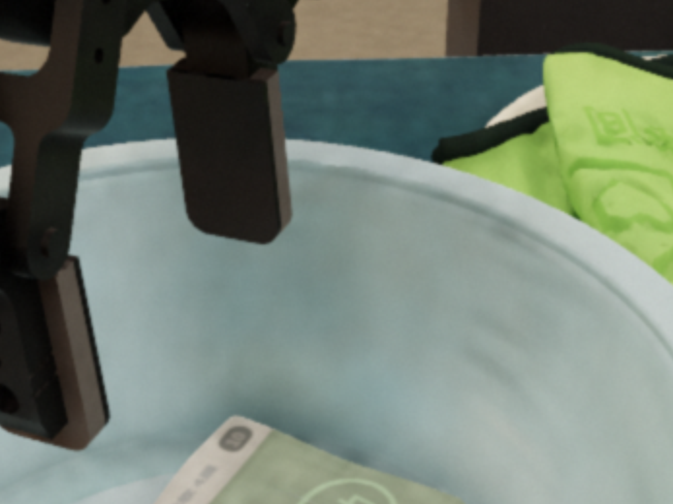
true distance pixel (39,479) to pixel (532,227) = 16.5 centimetres
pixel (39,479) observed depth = 45.3 centimetres
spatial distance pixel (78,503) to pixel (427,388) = 10.8 centimetres
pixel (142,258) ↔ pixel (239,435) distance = 6.0 centimetres
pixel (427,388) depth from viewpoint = 44.7 centimetres
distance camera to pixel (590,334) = 40.0 centimetres
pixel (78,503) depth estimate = 44.5 centimetres
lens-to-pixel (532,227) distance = 41.3 centimetres
